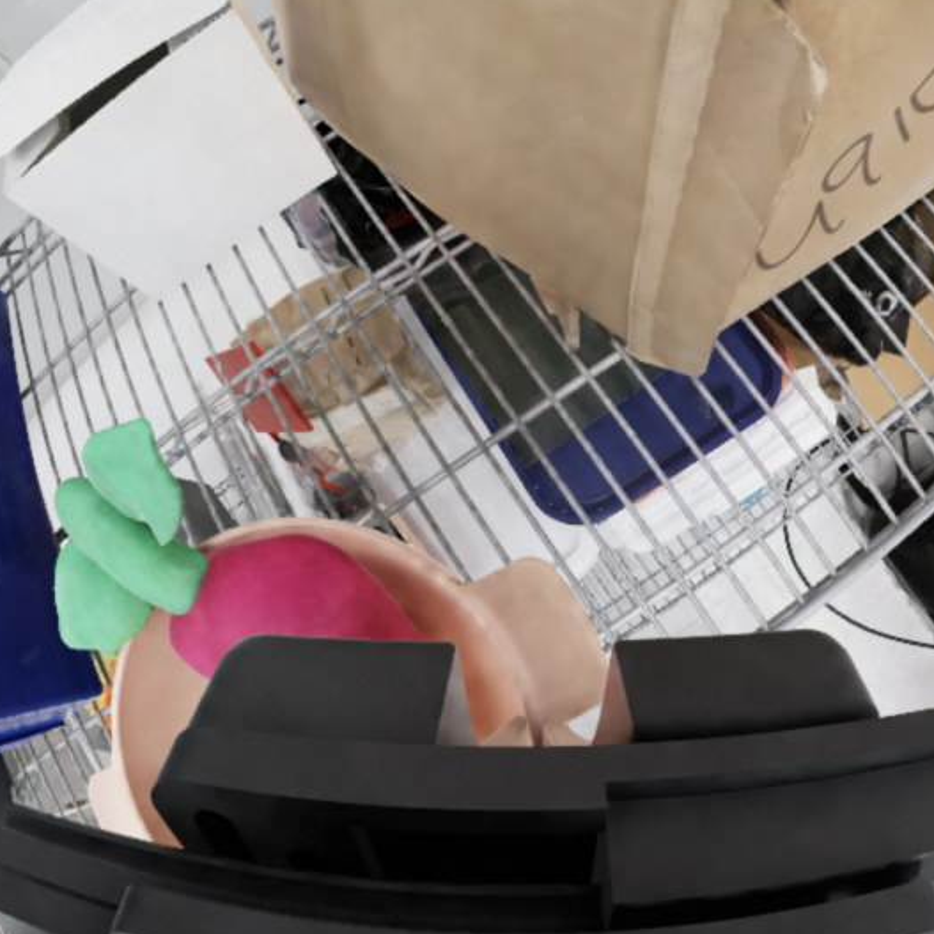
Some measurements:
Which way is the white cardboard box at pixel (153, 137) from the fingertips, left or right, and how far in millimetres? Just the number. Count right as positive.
-182

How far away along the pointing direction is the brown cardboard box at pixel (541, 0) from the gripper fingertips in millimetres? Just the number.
98

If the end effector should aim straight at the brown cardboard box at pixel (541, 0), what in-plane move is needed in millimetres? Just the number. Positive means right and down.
+3, -178

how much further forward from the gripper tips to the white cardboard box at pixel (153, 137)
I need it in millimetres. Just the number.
188

